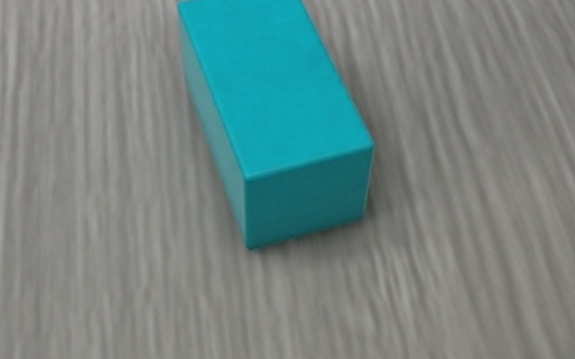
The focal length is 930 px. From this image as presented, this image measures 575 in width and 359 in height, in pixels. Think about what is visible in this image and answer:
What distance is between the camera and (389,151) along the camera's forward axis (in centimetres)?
20.8

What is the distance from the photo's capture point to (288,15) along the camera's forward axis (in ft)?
0.644

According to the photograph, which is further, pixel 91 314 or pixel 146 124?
pixel 146 124

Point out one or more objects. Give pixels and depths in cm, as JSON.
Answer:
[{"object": "teal block", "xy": [314, 143], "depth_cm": 17.6}]

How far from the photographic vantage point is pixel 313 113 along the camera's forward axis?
0.180 meters

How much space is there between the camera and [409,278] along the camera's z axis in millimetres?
189

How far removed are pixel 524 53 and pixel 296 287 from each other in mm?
87

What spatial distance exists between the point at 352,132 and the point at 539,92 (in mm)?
64

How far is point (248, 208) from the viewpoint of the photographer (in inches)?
7.04

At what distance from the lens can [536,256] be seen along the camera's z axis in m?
0.192

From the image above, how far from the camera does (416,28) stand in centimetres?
23.1

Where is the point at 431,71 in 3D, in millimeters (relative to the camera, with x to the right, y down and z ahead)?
(35, -26, 222)

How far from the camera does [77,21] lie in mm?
230

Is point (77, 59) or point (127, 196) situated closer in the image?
point (127, 196)

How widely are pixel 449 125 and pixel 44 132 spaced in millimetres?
92

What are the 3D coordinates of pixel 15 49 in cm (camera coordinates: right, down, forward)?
(-6.6, -3.2, 22.4)

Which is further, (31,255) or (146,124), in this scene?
(146,124)
